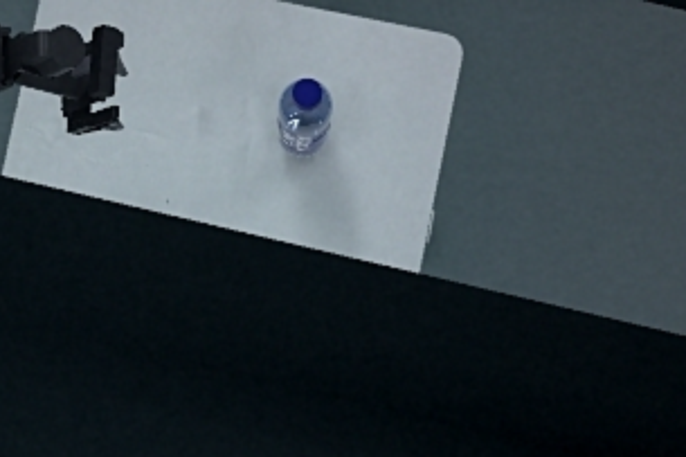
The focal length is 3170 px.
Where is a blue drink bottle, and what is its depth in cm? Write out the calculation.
Pixel: (293, 129)
Endpoints: (276, 118), (330, 118)
Size in the image = 330 - 276 = 54 px
Physical size: about 7.4 cm
Distance from the camera = focal length * physical size / size in the image = 3170 * 7.4 / 54 = 434.4 cm
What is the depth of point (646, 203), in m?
5.27
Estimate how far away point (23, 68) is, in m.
4.08
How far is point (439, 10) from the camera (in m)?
5.33
